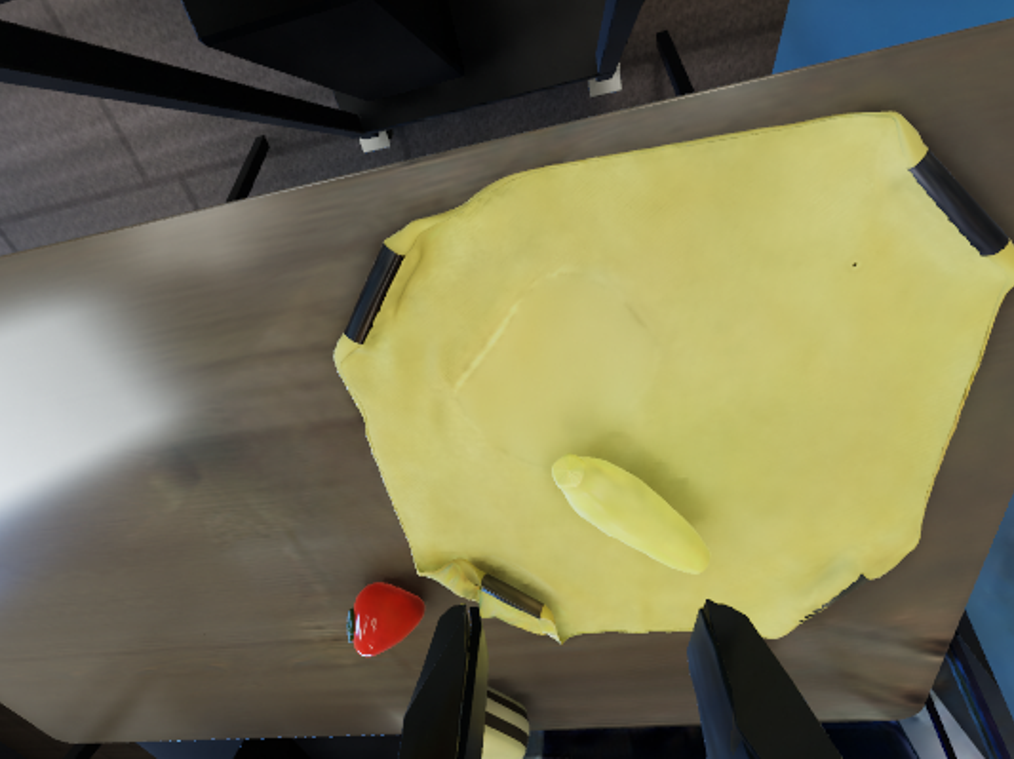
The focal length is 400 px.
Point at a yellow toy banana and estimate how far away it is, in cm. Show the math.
Location: (642, 522)
Opposite edges: (615, 538), (649, 487)
Size in pixels = sqrt((649 - 615)**2 + (538 - 487)**2) = 61 px
Physical size ~ 3.0 cm
Depth = focal length * physical size / size in pixels = 400 * 3.0 / 61 = 19.7 cm
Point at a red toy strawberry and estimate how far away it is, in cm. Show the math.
Location: (375, 630)
Opposite edges: (359, 595), (403, 638)
Size in pixels = sqrt((403 - 359)**2 + (638 - 595)**2) = 62 px
Physical size ~ 3.9 cm
Depth = focal length * physical size / size in pixels = 400 * 3.9 / 62 = 25.2 cm
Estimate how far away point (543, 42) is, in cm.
60.7
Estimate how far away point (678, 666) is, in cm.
30.4
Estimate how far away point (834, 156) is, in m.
0.148
